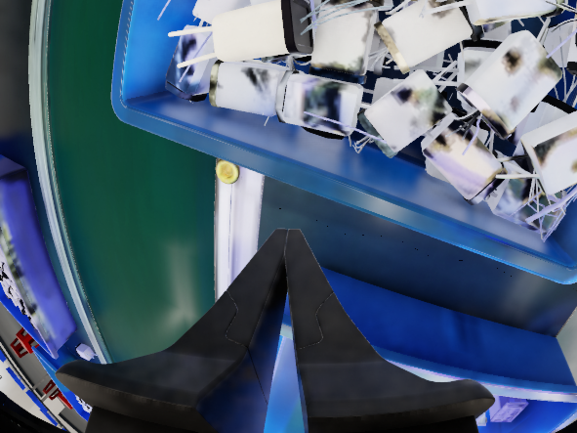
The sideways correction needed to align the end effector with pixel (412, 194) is 5.5 cm right.
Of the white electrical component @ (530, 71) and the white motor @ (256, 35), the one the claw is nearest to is the white motor.
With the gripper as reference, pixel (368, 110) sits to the right.
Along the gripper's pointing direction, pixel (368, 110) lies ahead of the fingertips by 7.0 cm.
